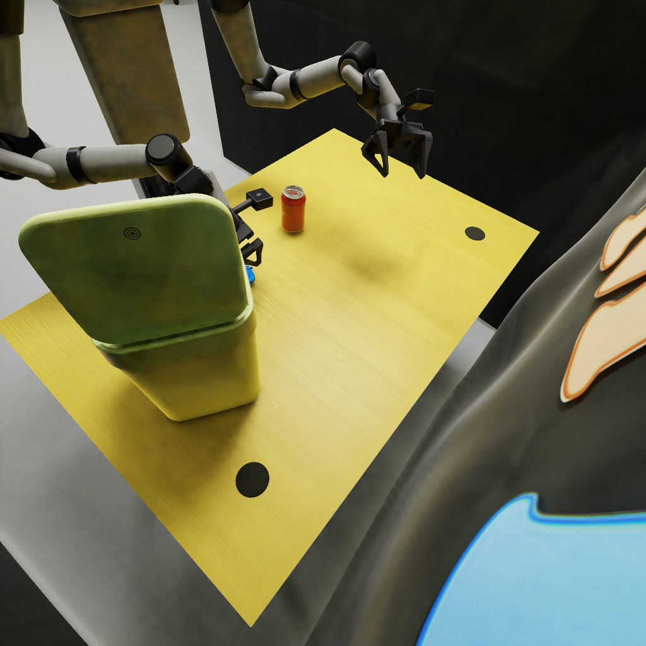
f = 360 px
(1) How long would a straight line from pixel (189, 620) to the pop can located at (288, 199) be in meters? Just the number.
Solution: 1.275
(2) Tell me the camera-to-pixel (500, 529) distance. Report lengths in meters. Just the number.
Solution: 0.292
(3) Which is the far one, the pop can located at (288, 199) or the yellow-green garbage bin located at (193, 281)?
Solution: pop can
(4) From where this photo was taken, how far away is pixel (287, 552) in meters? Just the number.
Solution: 0.586
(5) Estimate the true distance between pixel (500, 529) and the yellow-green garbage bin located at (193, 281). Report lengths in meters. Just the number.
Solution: 0.383
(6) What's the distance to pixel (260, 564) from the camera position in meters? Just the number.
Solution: 0.575
